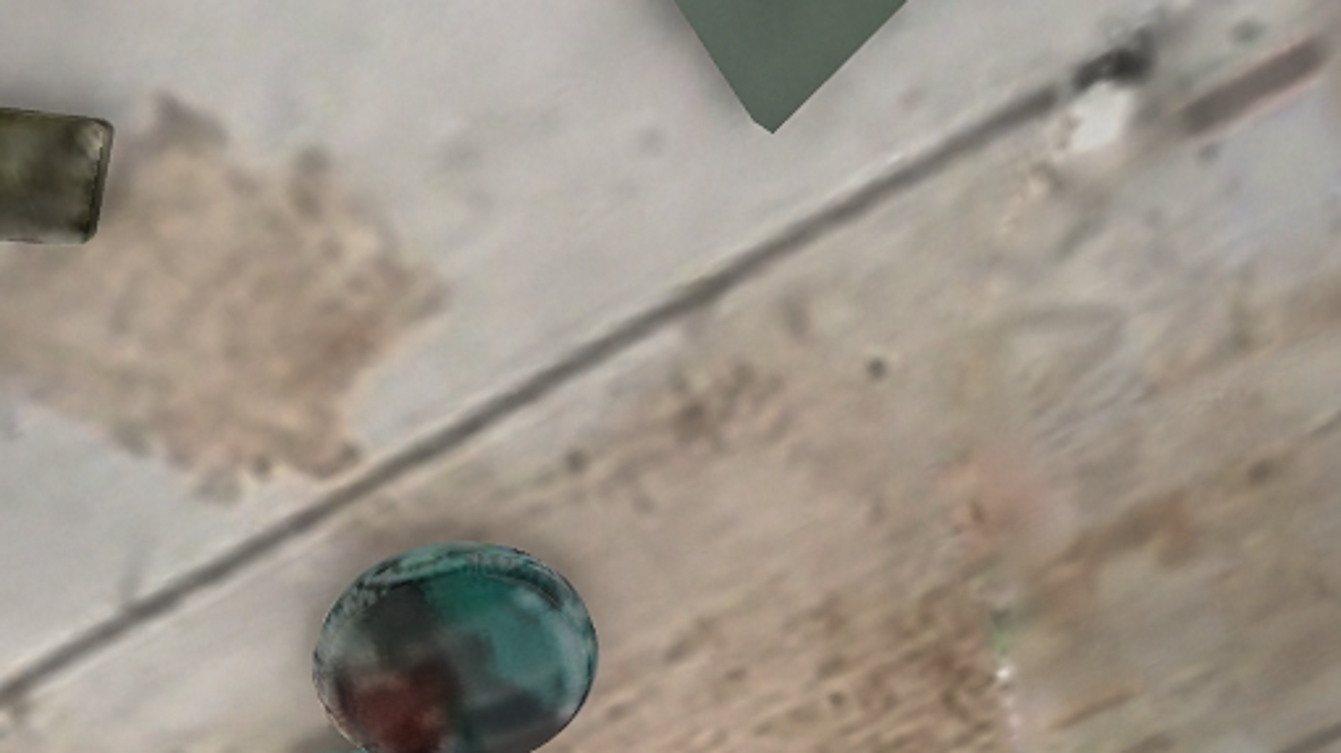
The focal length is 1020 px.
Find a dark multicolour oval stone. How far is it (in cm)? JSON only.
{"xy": [452, 636], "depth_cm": 10.6}
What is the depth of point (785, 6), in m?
0.085
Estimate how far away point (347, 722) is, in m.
0.111
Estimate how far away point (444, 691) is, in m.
0.109
